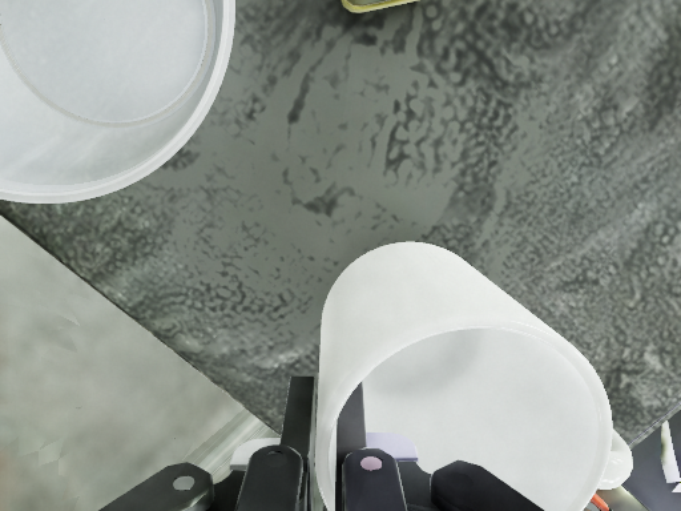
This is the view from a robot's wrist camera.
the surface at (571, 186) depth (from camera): 26.1 centimetres
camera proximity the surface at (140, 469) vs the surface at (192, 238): The surface at (192, 238)
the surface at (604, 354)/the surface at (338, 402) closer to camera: The surface at (338, 402)
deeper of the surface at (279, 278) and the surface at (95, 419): The surface at (95, 419)
